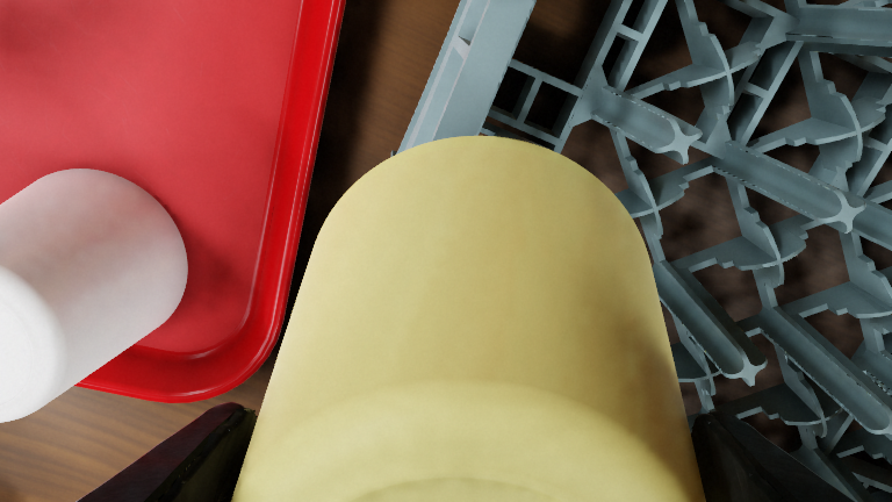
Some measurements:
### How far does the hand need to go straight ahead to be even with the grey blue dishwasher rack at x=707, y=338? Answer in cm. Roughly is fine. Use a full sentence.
Along the gripper's pointing direction, the grey blue dishwasher rack lies ahead of the fingertips by 12 centimeters.

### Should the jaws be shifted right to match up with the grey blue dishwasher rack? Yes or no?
Yes

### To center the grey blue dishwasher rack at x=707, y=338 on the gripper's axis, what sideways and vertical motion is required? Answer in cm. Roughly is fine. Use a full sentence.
It's 8 centimeters right and 7 centimeters down in the gripper's frame.

